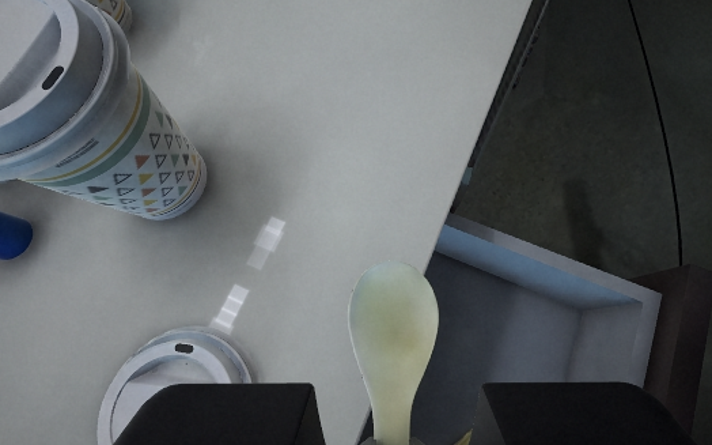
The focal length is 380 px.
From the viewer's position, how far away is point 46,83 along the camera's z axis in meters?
0.153

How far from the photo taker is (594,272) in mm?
298

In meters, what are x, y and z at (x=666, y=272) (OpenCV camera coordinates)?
(0.252, 0.041, 0.295)

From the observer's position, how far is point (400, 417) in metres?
0.138

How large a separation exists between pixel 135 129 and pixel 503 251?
0.275 meters

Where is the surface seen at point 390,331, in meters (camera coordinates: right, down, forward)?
(0.015, 0.045, 0.157)

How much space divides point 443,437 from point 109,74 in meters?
0.381

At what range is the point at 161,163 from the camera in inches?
8.43

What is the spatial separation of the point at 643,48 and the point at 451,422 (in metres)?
1.512

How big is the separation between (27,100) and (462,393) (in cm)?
38.4

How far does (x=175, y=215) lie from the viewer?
0.265 m

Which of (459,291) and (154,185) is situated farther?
(459,291)

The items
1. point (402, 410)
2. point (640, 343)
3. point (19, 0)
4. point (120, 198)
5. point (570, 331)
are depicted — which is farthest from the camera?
point (570, 331)

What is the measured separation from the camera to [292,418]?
0.136 ft

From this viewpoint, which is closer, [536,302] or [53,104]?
[53,104]

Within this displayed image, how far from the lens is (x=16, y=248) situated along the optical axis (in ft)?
0.866

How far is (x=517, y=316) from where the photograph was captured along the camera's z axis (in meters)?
0.387
